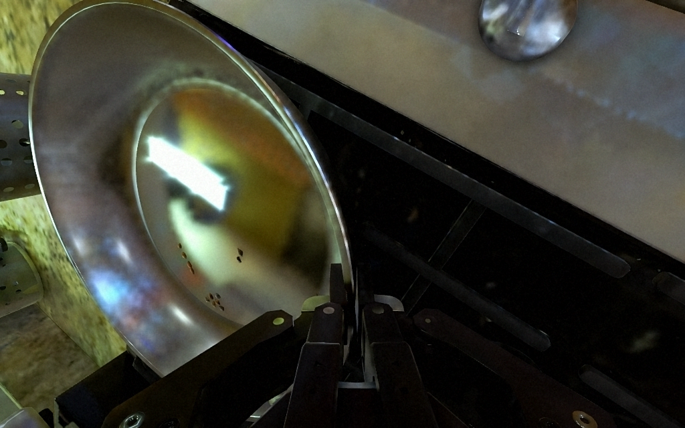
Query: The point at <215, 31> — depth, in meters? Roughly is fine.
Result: Approximately 0.25 meters.
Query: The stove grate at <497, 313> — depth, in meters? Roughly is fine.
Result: Approximately 0.19 meters.
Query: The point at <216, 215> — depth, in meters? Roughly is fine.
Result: Approximately 0.23 meters.
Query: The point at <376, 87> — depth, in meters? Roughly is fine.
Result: Approximately 0.19 meters.
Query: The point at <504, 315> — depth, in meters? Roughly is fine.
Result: Approximately 0.19 meters.
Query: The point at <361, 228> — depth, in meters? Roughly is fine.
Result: Approximately 0.21 meters.
